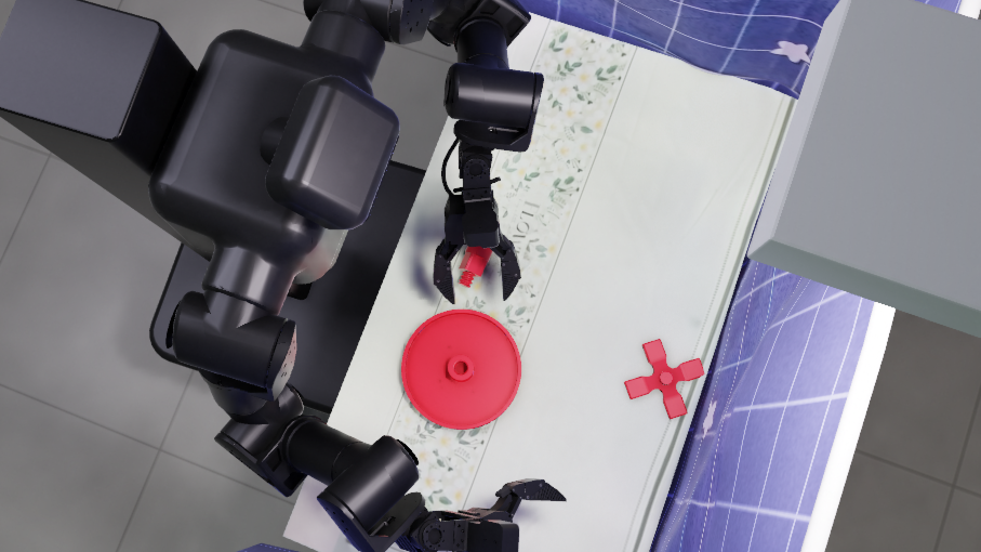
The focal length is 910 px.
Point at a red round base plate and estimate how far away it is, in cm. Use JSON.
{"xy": [454, 384], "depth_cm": 150.8}
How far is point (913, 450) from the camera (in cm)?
214.8
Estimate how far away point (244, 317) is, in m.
1.06
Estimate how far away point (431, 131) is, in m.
2.38
